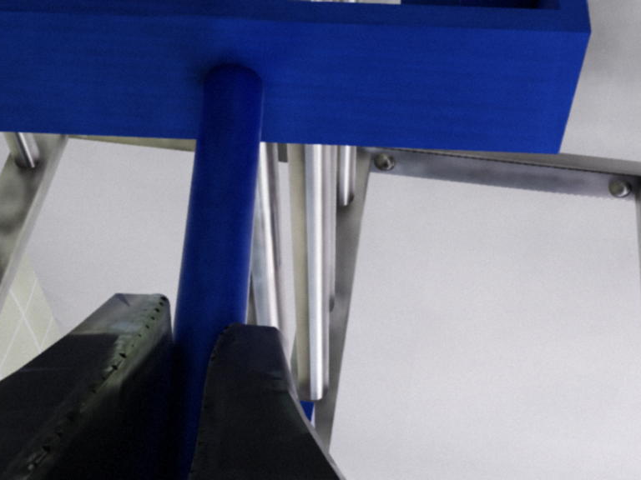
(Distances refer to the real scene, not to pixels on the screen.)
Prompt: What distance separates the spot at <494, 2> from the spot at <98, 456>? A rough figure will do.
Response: Around 9 centimeters.

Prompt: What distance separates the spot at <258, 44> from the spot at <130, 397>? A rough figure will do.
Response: Around 6 centimeters.

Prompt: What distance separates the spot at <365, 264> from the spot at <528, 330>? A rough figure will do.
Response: Around 12 centimeters.

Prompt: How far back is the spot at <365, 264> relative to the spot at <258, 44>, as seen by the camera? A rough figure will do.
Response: It's 45 centimeters deeper.

